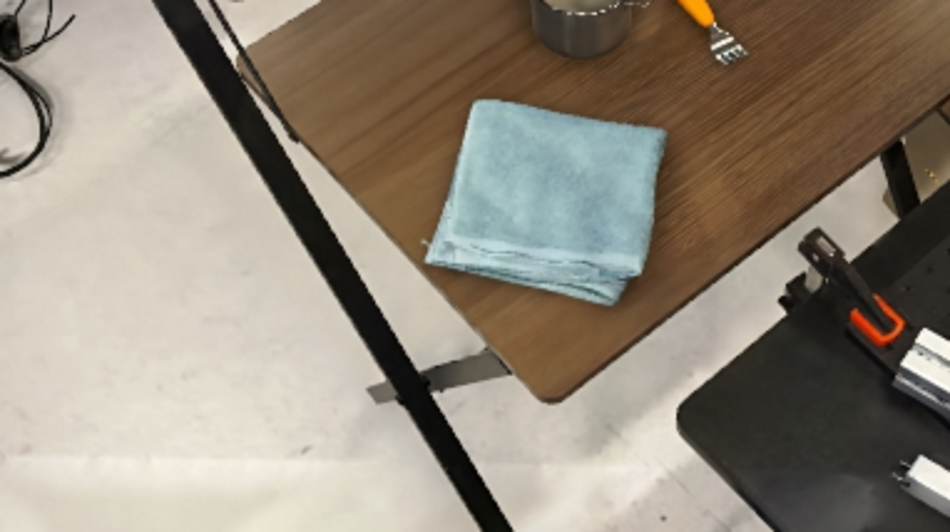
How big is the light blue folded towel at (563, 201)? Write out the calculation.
True size ≈ 17.6 cm
Opposite edges: (452, 175), (653, 222)
Size in pixels = √((653 − 452)² + (222 − 175)²) = 206 px
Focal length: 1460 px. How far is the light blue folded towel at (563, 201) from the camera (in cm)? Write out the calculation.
Depth = focal length × true size ÷ size in pixels = 1460 × 17.6 ÷ 206 = 124.7 cm
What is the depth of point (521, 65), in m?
1.320
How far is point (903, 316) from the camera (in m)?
1.175
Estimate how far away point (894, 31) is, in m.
1.354
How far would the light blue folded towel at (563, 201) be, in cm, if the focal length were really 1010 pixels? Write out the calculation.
Depth = focal length × true size ÷ size in pixels = 1010 × 17.6 ÷ 206 = 86.3 cm
